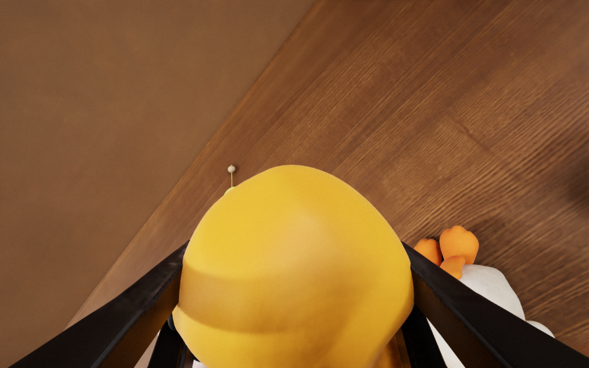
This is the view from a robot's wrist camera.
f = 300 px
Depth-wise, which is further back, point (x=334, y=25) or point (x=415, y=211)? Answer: It would be point (x=334, y=25).
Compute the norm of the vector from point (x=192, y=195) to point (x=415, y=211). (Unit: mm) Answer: Straight line: 379 mm.
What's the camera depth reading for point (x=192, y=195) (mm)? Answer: Depth: 532 mm.
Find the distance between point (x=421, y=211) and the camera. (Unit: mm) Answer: It's roughly 303 mm from the lens.
